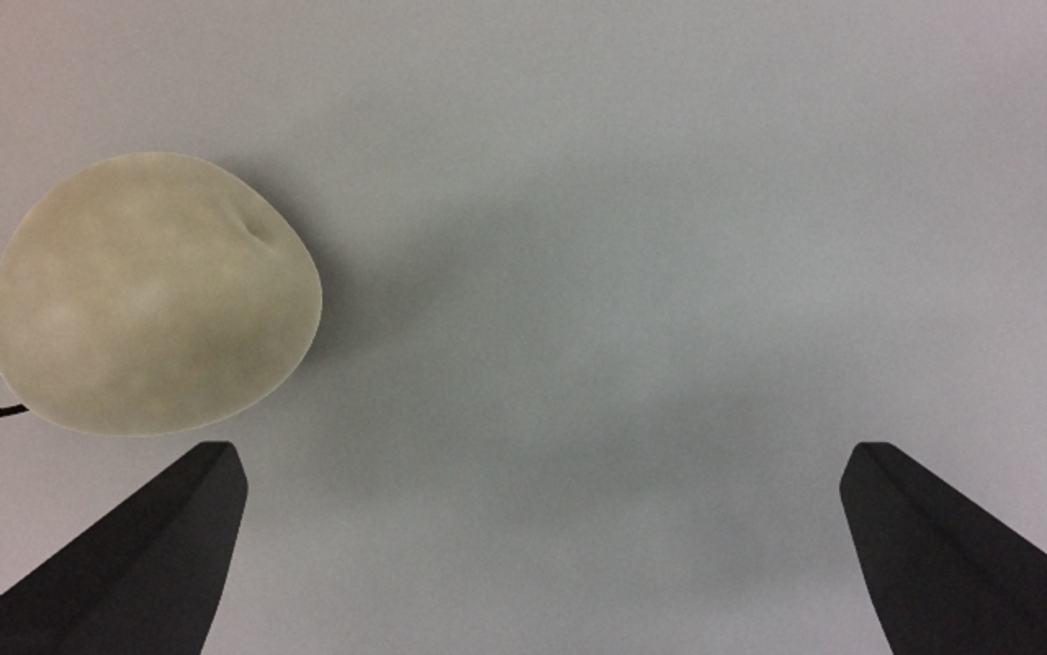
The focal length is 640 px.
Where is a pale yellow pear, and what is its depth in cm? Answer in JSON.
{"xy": [126, 243], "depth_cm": 14.4}
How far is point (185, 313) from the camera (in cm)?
14.8
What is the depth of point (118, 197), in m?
0.148
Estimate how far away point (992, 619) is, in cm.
6.5
